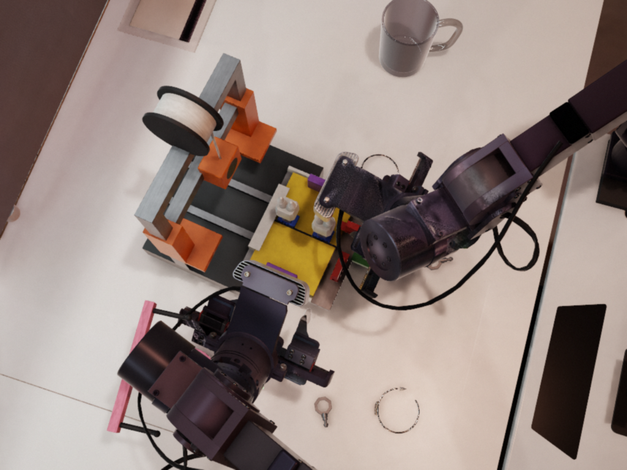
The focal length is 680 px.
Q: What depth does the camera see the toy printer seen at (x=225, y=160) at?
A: 29.2 in
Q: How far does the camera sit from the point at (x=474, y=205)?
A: 22.7 in
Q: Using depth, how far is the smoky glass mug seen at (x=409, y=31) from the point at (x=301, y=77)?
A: 6.5 in
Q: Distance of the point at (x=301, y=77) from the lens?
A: 38.1 in
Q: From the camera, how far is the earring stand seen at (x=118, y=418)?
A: 26.1 in
